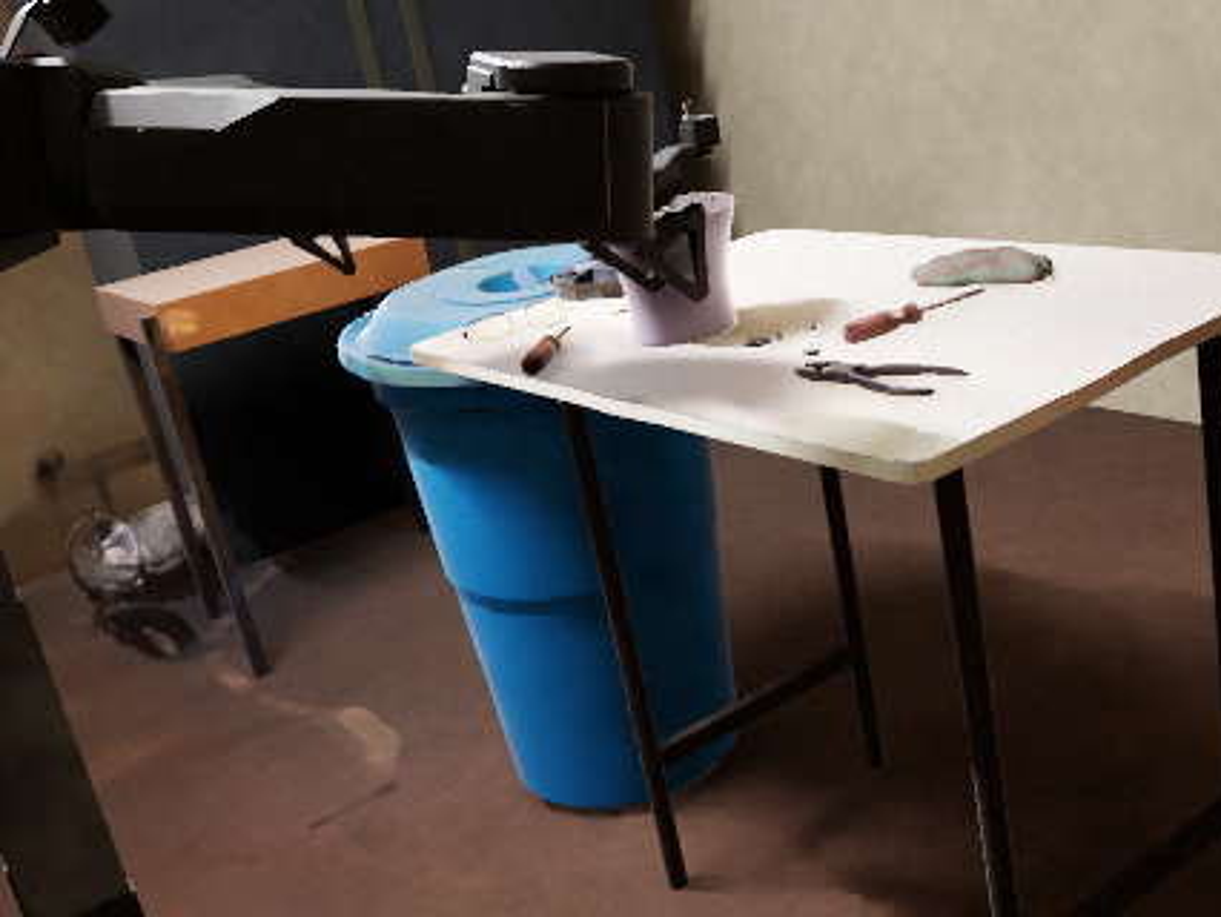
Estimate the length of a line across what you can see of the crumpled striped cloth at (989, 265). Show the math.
True span ≈ 15.8 cm
Endpoints: (911, 271), (1051, 262)
Span in the image = √((1051 − 911)² + (271 − 262)²) = 140 px
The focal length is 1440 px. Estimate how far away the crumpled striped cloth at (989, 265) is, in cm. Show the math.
Distance = focal length × true span / span in the image = 1440 × 15.8 / 140 = 162.5 cm
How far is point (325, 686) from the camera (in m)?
2.90
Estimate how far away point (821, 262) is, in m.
1.85
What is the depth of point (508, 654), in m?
2.19
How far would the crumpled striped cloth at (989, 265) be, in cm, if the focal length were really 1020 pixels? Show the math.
Distance = focal length × true span / span in the image = 1020 × 15.8 / 140 = 115.1 cm
